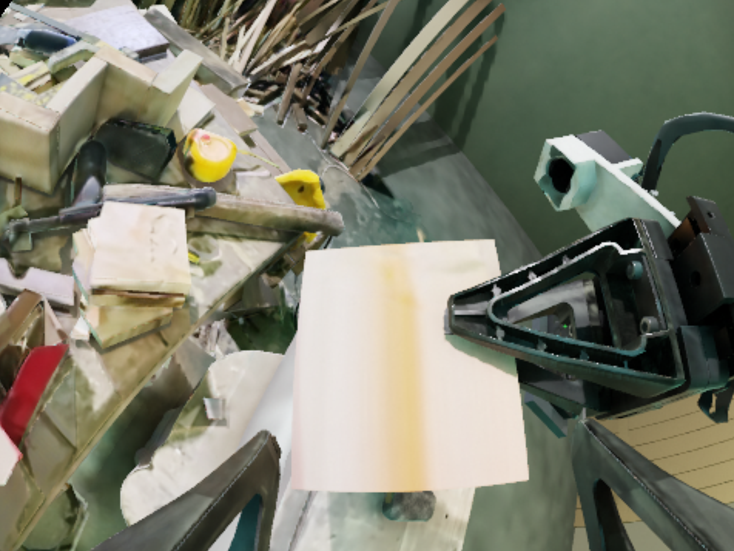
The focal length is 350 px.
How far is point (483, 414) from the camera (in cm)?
10.0
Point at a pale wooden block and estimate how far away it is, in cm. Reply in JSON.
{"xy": [358, 372], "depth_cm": 10.8}
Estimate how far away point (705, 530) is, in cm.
3.8
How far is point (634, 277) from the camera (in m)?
0.10
